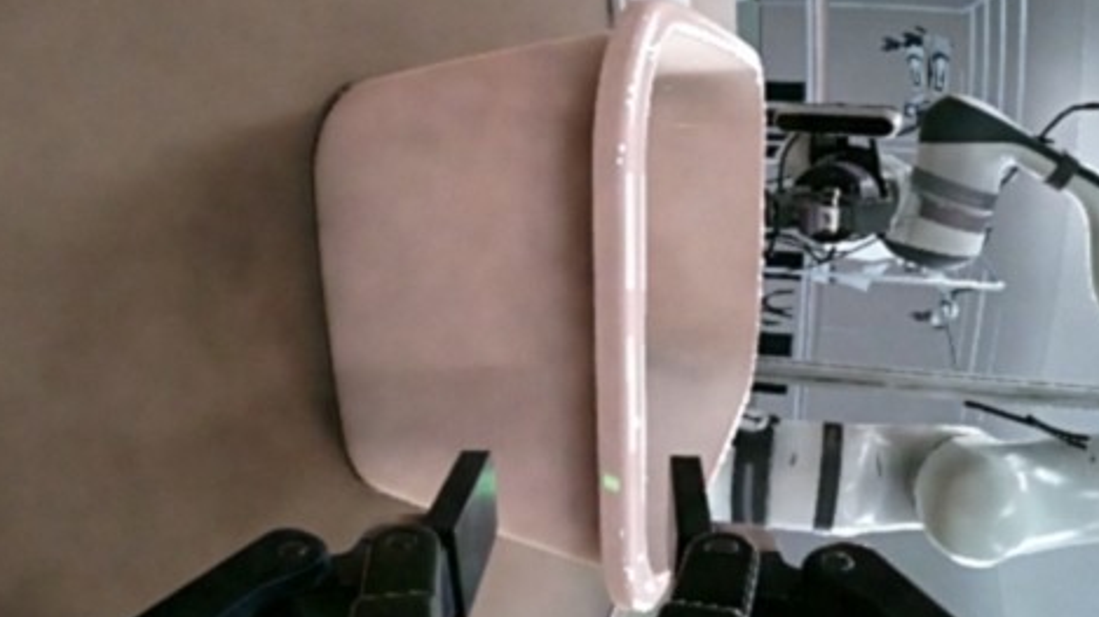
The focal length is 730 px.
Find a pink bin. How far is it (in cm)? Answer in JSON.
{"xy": [591, 353], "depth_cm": 23.3}
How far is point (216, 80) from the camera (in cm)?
21.4
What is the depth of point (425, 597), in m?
0.094
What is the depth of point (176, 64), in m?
0.196
